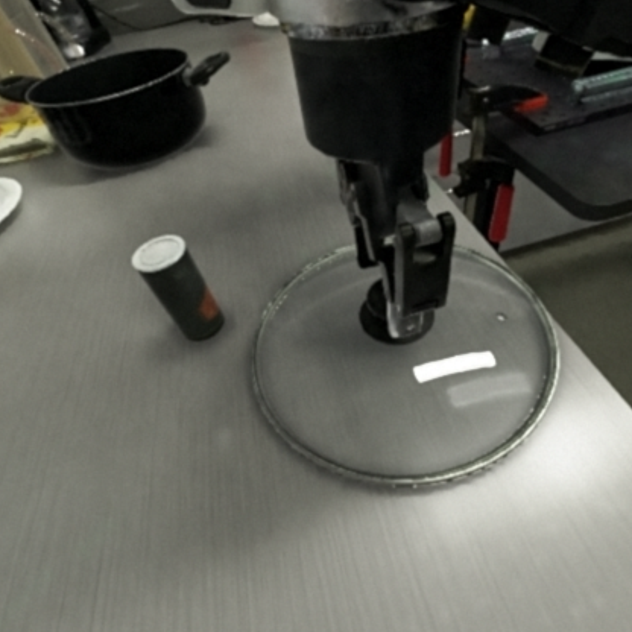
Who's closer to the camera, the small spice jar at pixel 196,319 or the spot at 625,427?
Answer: The spot at 625,427
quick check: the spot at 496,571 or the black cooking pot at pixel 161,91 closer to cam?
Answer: The spot at 496,571
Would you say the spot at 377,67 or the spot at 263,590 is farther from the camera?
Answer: The spot at 263,590
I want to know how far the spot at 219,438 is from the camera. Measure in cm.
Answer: 29.7 centimetres
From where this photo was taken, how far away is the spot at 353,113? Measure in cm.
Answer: 15.6 centimetres
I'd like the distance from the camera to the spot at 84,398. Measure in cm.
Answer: 34.7 centimetres
